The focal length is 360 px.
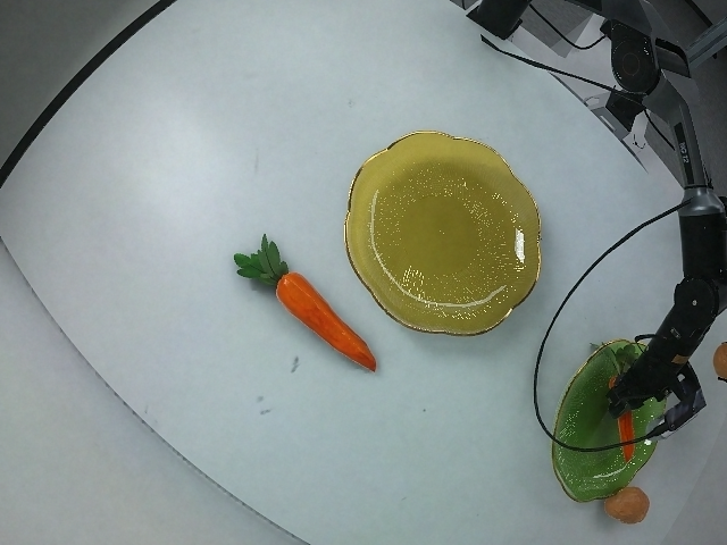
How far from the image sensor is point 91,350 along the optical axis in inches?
14.23

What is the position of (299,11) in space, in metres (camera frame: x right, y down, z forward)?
(-0.102, -0.414, 0.462)

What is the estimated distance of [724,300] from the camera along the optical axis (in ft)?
0.774

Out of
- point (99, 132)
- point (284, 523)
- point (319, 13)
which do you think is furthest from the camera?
point (319, 13)

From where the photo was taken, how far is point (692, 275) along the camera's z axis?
265mm

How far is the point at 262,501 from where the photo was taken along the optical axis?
364 mm

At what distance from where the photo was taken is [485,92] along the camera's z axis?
478 millimetres

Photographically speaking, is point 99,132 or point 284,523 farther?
point 99,132

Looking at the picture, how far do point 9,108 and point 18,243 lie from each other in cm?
29.7

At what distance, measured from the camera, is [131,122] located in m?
0.407

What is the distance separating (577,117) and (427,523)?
66.3cm

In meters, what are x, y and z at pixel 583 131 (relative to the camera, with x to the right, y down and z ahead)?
(0.369, -0.238, 0.495)

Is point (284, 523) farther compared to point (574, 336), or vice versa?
point (574, 336)

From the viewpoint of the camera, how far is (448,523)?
386mm

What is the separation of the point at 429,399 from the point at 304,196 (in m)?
0.284

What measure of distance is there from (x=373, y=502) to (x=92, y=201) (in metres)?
0.536

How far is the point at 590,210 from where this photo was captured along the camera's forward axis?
18.63 inches
